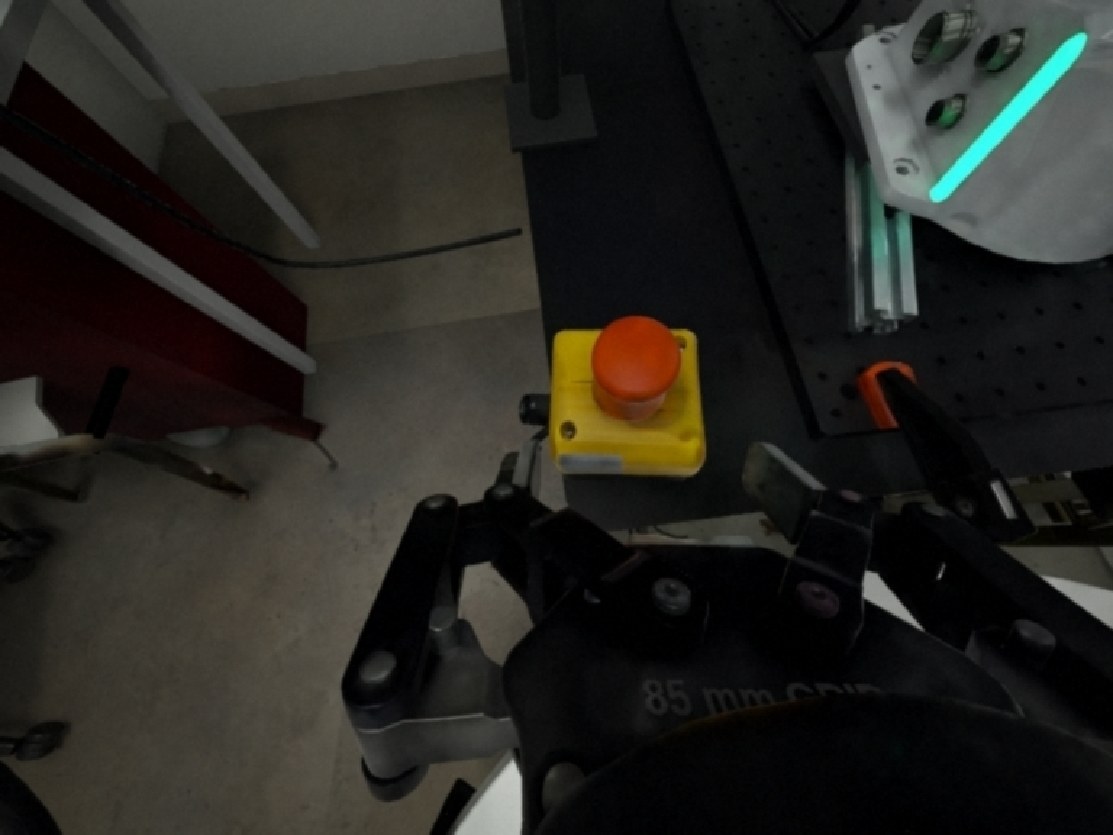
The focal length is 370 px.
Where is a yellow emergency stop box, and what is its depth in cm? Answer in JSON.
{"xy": [594, 410], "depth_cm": 18.6}
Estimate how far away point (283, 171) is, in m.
1.383
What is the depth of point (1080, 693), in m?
0.064
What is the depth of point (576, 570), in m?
0.078
